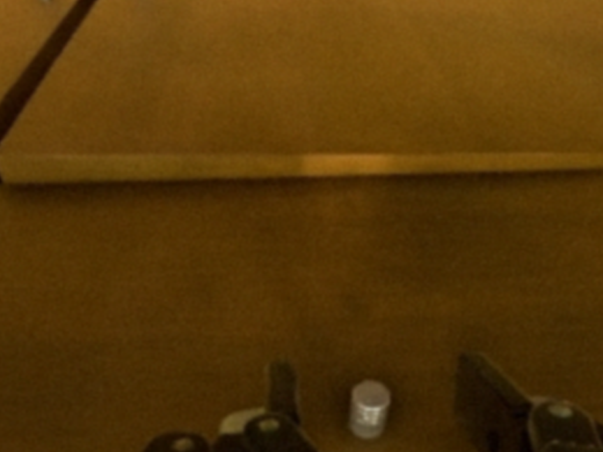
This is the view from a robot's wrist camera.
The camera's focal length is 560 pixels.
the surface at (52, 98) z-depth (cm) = 35.7
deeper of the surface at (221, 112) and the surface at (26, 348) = surface at (221, 112)
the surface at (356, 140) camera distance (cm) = 32.5
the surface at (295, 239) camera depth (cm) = 26.4
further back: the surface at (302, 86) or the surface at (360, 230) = surface at (302, 86)
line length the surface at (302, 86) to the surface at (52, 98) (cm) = 15.4
